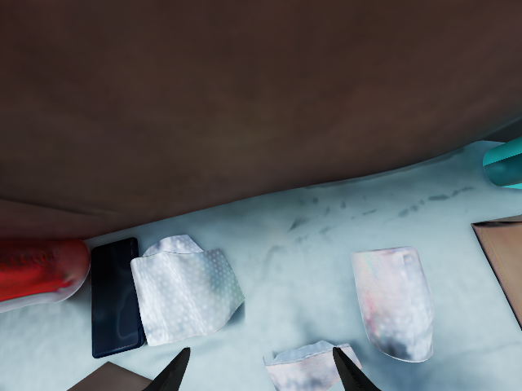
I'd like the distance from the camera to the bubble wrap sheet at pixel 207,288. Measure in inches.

Maybe 8.8 in.

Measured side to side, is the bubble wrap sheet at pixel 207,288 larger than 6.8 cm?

yes

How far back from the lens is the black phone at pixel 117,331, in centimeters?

Somewhere near 25.8 cm.

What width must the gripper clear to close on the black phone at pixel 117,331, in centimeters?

That'd be about 7.2 cm.

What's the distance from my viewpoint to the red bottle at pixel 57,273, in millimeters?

It's roughly 246 mm from the lens.

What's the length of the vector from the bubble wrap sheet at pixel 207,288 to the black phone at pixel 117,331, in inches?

Around 6.6 in, point to point.

